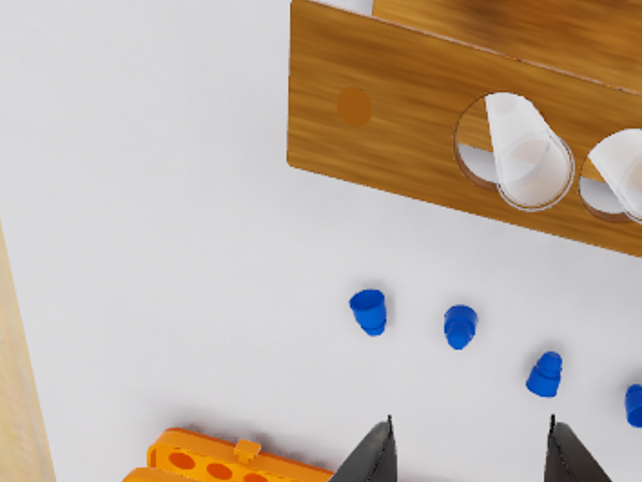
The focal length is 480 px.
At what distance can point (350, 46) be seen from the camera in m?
0.109

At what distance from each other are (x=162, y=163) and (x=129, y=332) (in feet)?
0.333

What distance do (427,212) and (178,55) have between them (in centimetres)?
10.7

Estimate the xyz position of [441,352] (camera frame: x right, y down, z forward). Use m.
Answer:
(0.062, 0.057, 0.230)

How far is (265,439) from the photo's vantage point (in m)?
0.297

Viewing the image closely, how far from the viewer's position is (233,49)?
207 millimetres

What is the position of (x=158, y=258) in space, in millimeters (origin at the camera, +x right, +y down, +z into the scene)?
(-69, 12, 260)

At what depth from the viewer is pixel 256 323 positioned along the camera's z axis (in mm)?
259

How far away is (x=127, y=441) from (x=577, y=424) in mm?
279

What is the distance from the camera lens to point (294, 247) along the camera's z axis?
233 millimetres

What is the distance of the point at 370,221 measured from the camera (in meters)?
0.215

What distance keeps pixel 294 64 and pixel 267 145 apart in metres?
0.103

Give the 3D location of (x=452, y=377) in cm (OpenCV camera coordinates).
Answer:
(6.9, 7.2, 23.4)

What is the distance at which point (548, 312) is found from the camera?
20.1 cm

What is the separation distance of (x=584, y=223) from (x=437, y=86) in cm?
4.6

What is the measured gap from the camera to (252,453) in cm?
28.2

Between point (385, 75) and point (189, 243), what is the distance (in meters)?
0.163

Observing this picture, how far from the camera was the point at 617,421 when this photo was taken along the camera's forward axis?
0.692ft
